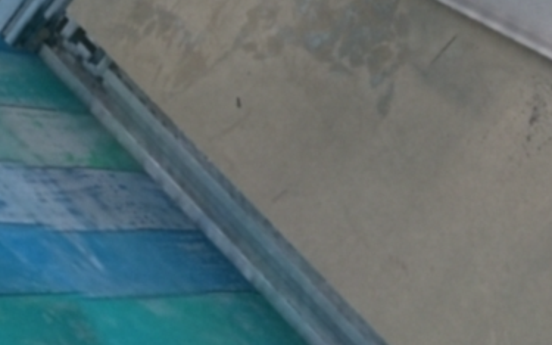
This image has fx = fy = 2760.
The distance from the camera to the point at (415, 255) comes out to 2.40 m.
The distance from the camera to the point at (479, 341) comes out to 2.37 m.
The distance from the camera to the point at (128, 189) comes out to 2.52 m.
